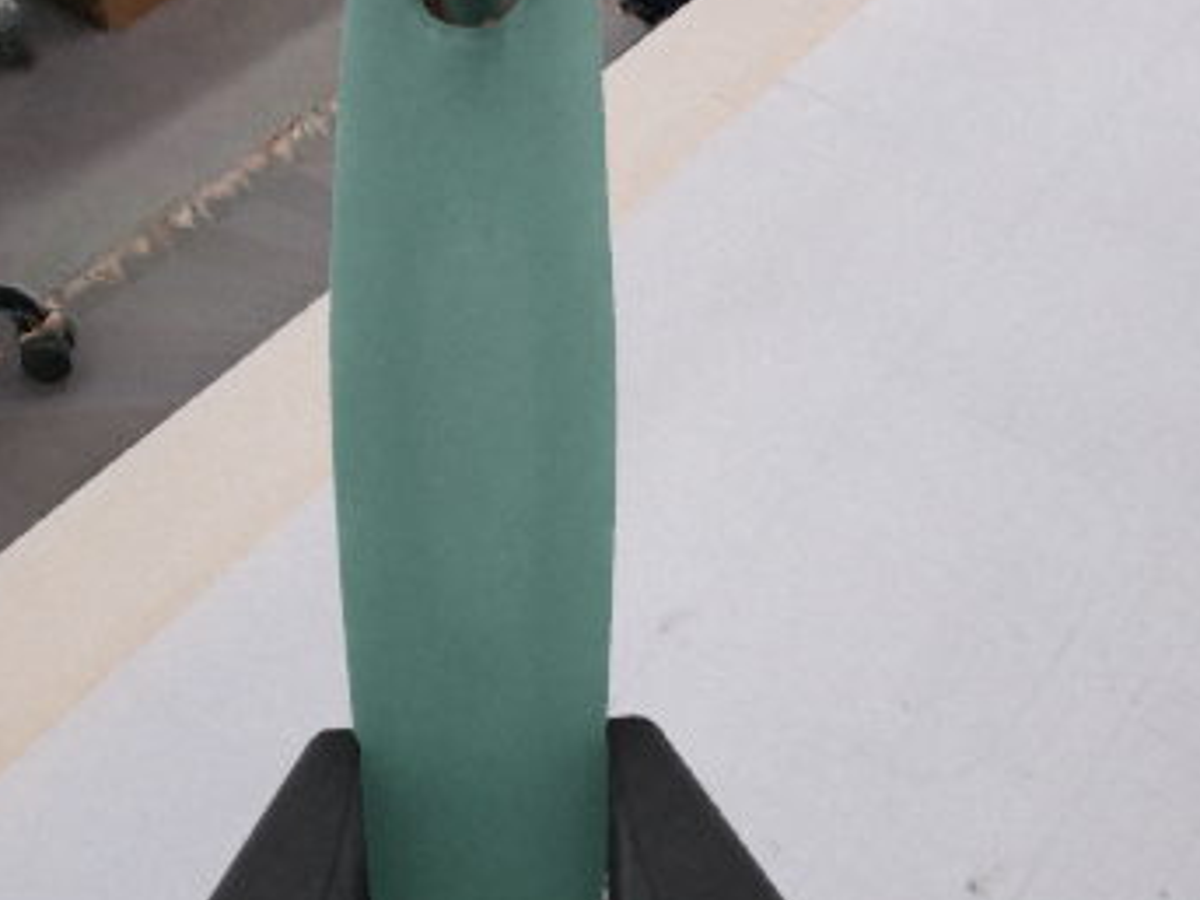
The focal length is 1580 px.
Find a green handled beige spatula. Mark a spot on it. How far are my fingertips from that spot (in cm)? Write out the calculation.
Where the fingertips would meet: pixel (487, 791), depth ≈ 10.7 cm
Green handled beige spatula: pixel (488, 660), depth ≈ 9.8 cm
Forward = object depth - fingertip depth = 9.8 - 10.7 = -0.9 cm
Right of the fingertips ≈ 0.0 cm
Down from the fingertips ≈ -1.2 cm
Distance = sqrt(forward^2 + right^2 + down^2) = sqrt((-0.9)^2 + 0.0^2 + (-1.2)^2) = 1.5 cm
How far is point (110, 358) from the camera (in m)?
1.508
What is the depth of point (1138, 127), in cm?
71.3
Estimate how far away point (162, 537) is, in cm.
58.8
